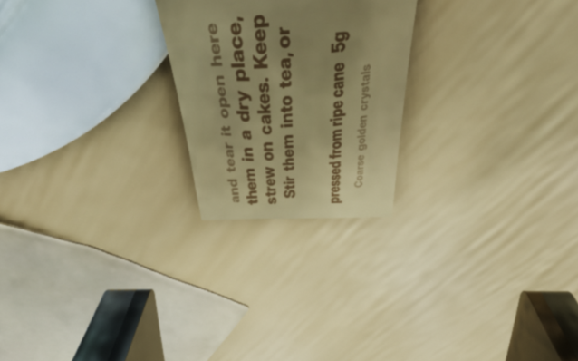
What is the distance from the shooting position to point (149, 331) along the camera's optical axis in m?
0.089

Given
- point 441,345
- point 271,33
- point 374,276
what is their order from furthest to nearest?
1. point 441,345
2. point 374,276
3. point 271,33

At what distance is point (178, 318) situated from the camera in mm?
164

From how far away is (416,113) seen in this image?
4.68 inches

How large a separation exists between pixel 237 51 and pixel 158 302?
86 millimetres

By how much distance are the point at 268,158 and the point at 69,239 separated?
61mm

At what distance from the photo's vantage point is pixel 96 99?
11.3cm

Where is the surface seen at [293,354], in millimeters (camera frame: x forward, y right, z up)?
(178, 2, -55)

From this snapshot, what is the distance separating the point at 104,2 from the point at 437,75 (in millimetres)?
65

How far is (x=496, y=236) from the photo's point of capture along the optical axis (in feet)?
0.468

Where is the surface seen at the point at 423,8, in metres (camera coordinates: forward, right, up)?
(0.104, 0.025, 0.032)

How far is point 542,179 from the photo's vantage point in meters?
0.130

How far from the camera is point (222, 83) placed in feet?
0.355

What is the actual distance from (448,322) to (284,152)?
8.3 centimetres

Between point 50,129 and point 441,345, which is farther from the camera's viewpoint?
point 441,345

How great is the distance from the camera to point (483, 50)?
109 millimetres

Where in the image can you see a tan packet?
(332, 86)

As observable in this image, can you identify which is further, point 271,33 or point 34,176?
point 34,176
